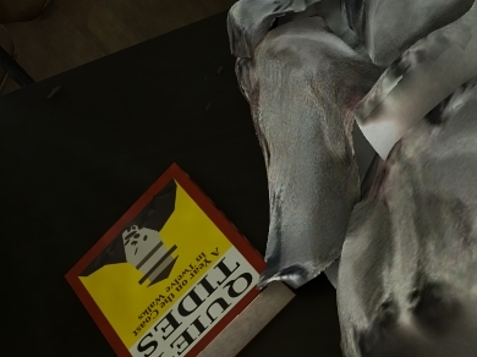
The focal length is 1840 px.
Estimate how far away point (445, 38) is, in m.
0.976
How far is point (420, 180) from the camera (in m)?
0.965
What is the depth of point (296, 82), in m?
1.090
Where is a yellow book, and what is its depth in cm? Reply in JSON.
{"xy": [179, 268], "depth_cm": 114.0}
